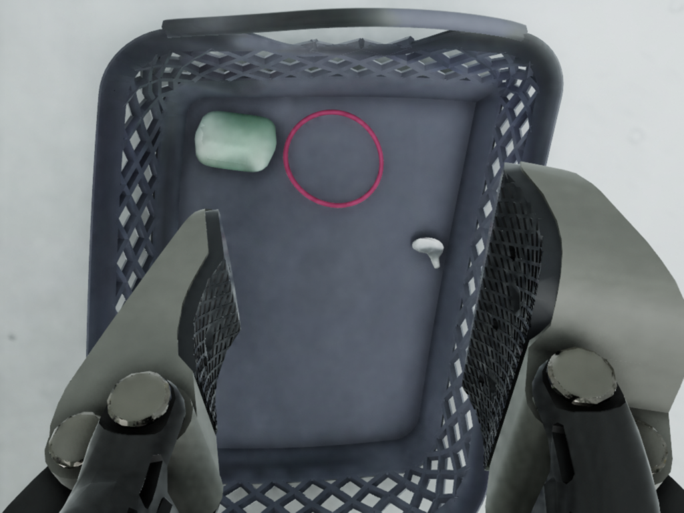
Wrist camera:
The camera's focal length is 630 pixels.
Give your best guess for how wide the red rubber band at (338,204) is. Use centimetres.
4.3 centimetres
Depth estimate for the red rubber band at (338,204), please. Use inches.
Depth: 10.9 inches.
